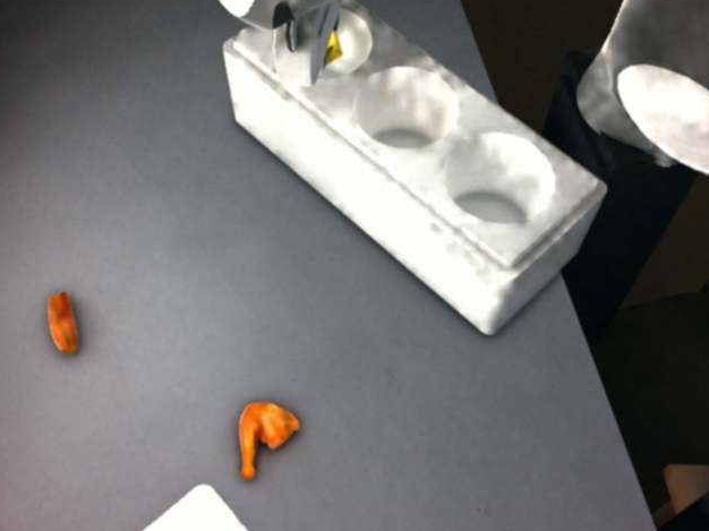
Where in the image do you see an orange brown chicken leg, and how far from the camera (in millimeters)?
(271, 431), 799 millimeters

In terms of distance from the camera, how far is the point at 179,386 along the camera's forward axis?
2.750 feet

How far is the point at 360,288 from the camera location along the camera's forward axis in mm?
893

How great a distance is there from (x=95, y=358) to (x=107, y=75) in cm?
37.1

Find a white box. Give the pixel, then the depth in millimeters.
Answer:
(481,216), 902 millimeters

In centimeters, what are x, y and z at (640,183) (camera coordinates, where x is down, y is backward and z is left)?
(-9.7, -102.3, -33.9)

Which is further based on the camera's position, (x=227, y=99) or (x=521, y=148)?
(x=227, y=99)

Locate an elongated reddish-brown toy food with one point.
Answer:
[62,326]

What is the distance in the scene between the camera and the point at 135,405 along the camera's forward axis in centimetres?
82.8

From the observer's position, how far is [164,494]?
78.7 cm

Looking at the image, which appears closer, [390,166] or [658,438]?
[390,166]

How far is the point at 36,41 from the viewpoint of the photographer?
1.062 meters

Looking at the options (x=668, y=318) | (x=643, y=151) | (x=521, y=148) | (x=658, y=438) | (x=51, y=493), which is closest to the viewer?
(x=51, y=493)

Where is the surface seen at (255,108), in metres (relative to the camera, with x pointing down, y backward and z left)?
(-0.170, -0.932, 0.107)

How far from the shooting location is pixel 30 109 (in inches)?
39.72

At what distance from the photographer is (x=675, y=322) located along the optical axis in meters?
1.437

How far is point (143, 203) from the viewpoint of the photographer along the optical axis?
37.17 inches

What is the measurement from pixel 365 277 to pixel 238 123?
0.822 feet

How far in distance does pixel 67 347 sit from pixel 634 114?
64.5 cm

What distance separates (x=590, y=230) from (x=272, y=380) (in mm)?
486
